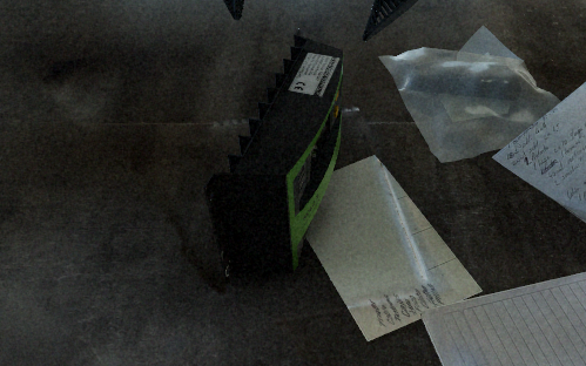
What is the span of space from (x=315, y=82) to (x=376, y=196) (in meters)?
0.120

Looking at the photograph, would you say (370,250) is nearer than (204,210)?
Yes

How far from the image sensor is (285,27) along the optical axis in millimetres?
670

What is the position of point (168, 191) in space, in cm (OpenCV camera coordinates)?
(-10.8, 0.8, 48.5)

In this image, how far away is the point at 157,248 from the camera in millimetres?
442

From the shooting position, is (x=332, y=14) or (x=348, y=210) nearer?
(x=348, y=210)

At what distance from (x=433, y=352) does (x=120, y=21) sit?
539 millimetres

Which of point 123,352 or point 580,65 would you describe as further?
point 580,65

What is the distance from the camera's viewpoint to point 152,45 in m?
0.647

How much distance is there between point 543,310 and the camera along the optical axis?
15.28 inches

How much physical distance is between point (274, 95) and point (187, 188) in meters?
0.131

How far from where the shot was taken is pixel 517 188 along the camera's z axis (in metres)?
0.476

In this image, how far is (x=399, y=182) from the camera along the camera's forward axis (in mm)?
485

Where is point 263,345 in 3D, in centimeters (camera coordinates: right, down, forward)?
(-2.0, 11.3, 38.0)

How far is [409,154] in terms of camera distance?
510 mm

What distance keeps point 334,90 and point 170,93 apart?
0.241 meters

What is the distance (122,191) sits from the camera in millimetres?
486
